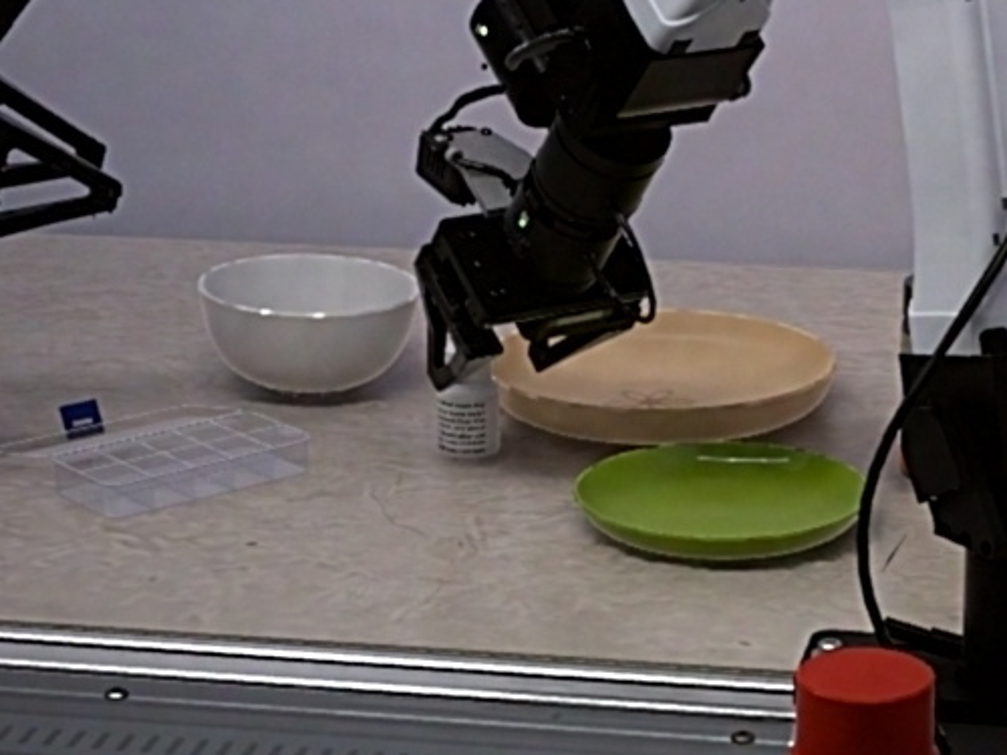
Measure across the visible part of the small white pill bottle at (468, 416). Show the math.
Physical span ≈ 4.3 cm
Edges: (468, 380), (468, 459)
Apparent span = 459 - 380 = 79 px
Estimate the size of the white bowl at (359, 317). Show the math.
Physical span ≈ 11.8 cm
Edges: (205, 325), (412, 325)
Apparent span = 412 - 205 = 207 px
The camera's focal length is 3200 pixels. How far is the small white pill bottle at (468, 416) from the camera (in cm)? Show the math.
Distance = focal length × physical span / apparent span = 3200 × 4.3 / 79 = 174.2 cm
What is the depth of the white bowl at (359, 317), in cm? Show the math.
Distance = focal length × physical span / apparent span = 3200 × 11.8 / 207 = 182.4 cm
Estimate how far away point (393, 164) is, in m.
2.23
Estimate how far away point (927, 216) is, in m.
1.34
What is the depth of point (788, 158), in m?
2.18
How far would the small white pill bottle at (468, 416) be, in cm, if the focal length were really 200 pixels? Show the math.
Distance = focal length × physical span / apparent span = 200 × 4.3 / 79 = 10.9 cm
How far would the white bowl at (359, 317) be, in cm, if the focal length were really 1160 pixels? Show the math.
Distance = focal length × physical span / apparent span = 1160 × 11.8 / 207 = 66.1 cm
